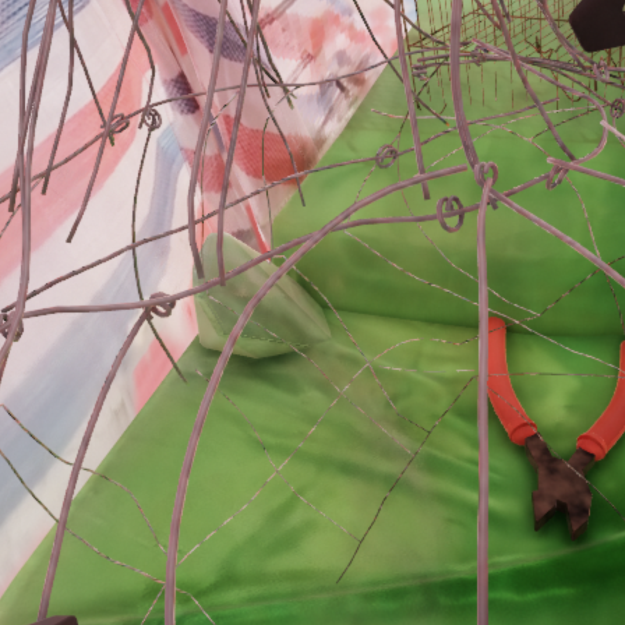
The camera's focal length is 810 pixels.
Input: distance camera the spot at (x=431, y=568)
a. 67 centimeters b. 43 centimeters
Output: b
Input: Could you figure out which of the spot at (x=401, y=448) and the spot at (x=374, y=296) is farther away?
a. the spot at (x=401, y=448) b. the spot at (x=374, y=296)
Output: b
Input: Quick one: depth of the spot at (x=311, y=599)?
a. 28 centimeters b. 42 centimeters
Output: b
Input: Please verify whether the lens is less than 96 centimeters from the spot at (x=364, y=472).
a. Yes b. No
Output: a
